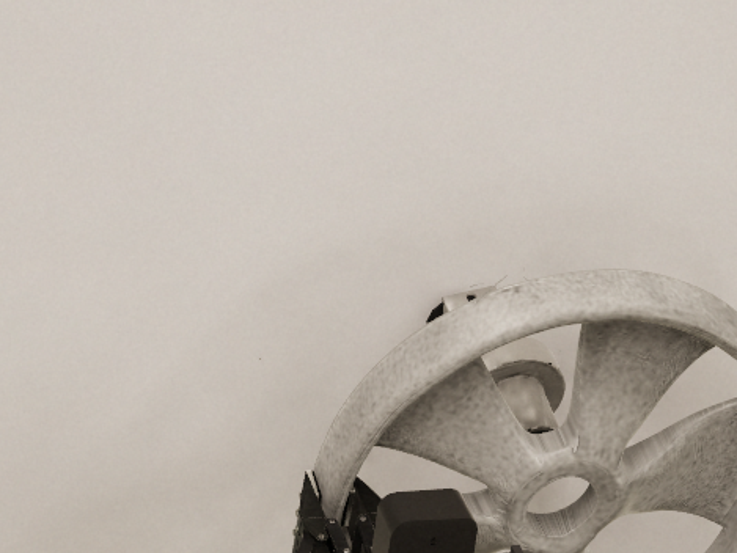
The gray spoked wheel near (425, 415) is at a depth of 2.64 metres.
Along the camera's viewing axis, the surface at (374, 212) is 2.71 metres out.
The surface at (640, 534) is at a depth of 2.97 metres.
